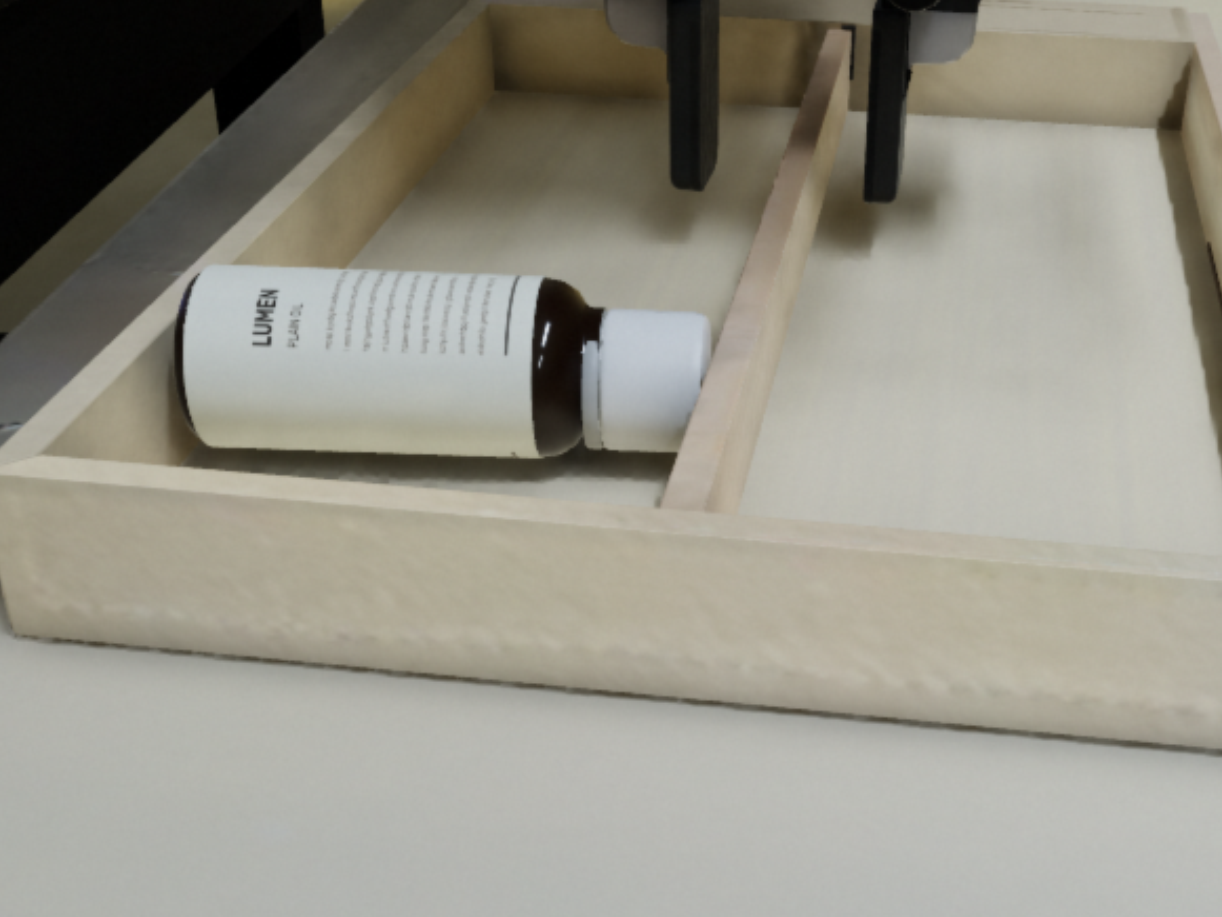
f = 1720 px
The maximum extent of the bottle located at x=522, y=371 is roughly 2.3 in.
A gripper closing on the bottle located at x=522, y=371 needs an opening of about 1.1 in.
